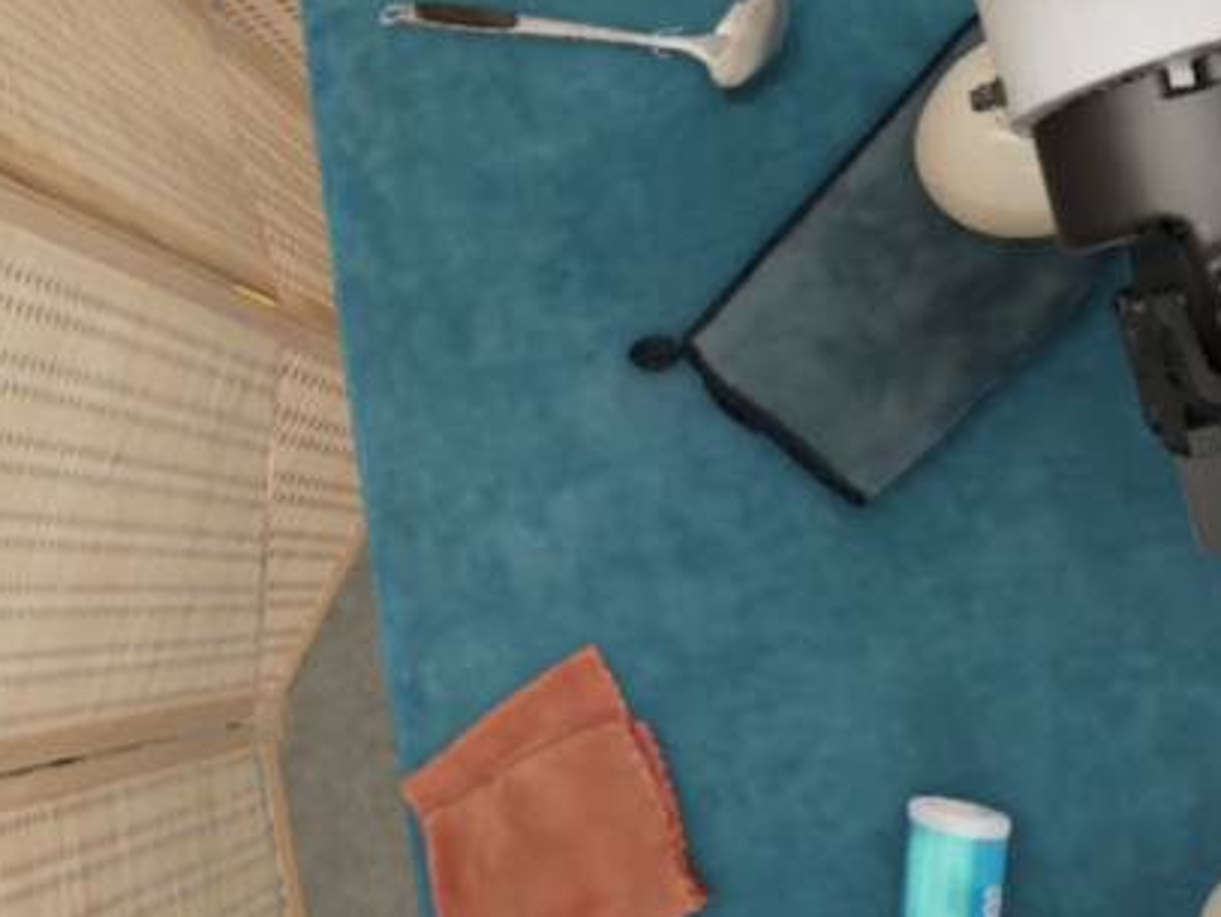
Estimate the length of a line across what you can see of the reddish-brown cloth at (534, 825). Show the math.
Real size ~ 16.4 cm
Endpoints: (430, 872), (664, 768)
Size in pixels = sqrt((664 - 430)**2 + (872 - 768)**2) = 256 px
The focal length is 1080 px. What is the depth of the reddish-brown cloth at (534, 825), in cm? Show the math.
Distance from the camera = focal length * real size / size in pixels = 1080 * 16.4 / 256 = 69.2 cm
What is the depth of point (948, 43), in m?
0.650
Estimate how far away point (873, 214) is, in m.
0.651
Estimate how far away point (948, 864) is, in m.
0.564
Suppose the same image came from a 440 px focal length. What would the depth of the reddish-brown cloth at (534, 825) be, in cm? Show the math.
Distance from the camera = focal length * real size / size in pixels = 440 * 16.4 / 256 = 28.2 cm
